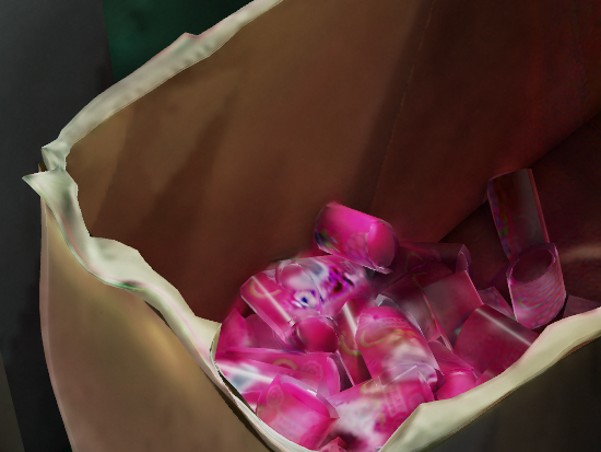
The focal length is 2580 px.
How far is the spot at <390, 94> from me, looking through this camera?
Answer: ~1.55 metres
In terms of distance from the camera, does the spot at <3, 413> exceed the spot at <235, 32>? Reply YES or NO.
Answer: YES
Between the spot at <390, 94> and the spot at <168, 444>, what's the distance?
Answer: ~0.29 metres
